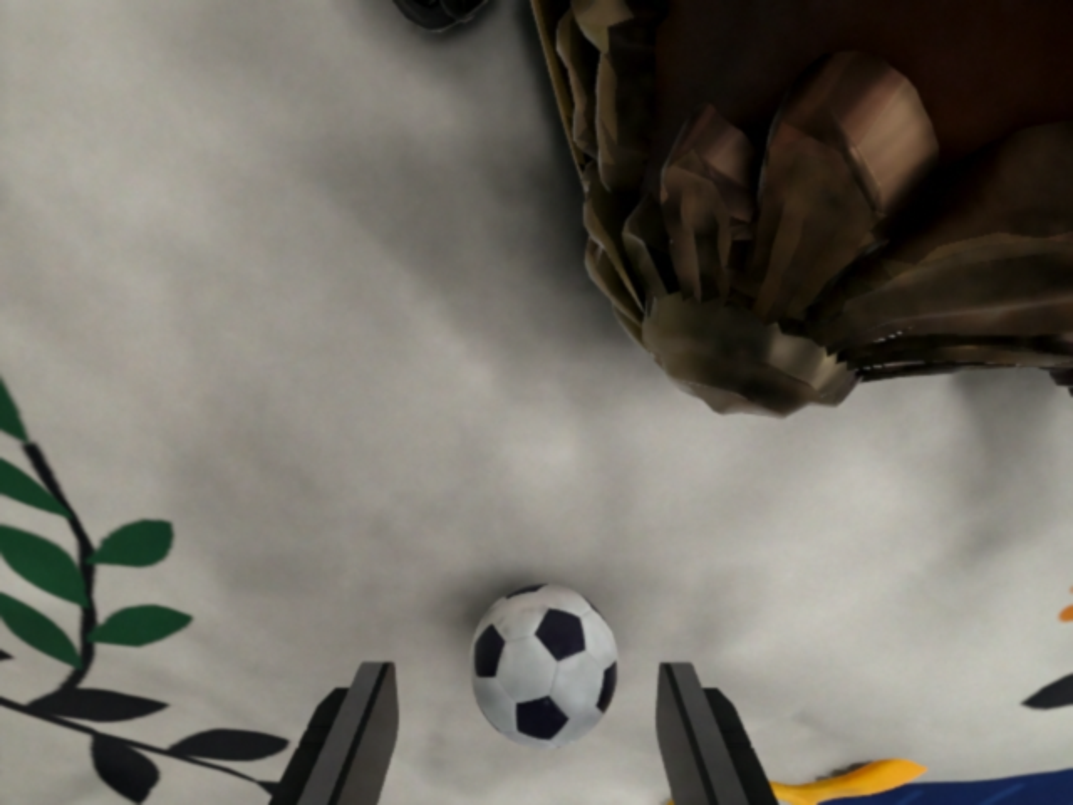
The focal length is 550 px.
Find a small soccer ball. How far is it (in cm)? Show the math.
Location: (540, 631)
Edge pixels: (469, 666), (618, 666)
Size in pixels = 618 - 469 = 149 px
Real size ≈ 3.4 cm
Depth = focal length · real size / size in pixels = 550 · 3.4 / 149 = 12.6 cm
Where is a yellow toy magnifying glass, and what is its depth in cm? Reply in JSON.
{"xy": [870, 779], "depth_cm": 18.7}
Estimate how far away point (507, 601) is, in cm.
13.1
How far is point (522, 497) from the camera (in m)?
0.124
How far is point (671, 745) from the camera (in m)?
0.116
